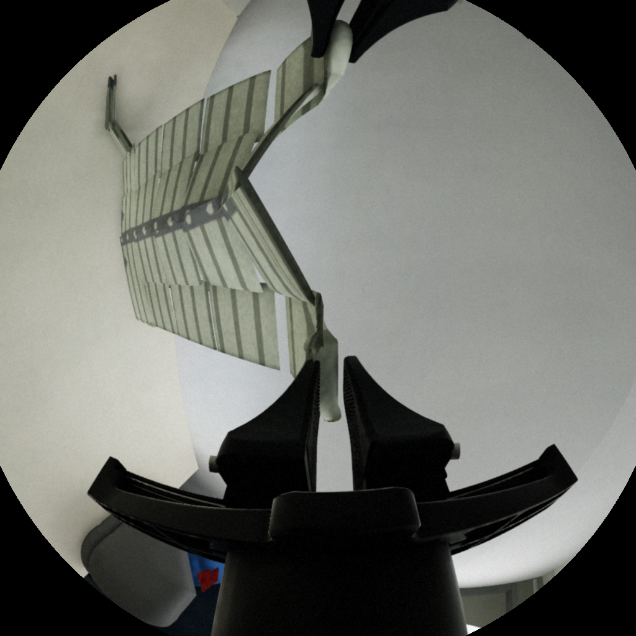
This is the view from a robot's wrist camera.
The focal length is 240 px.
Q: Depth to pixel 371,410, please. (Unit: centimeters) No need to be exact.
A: 7 cm
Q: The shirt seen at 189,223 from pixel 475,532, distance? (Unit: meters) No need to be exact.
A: 0.25 m
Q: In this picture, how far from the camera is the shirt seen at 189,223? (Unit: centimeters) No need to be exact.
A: 18 cm
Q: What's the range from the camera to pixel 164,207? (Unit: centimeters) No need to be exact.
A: 20 cm
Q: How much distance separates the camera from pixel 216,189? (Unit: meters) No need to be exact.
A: 0.16 m
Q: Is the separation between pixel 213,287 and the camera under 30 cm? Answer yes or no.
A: Yes
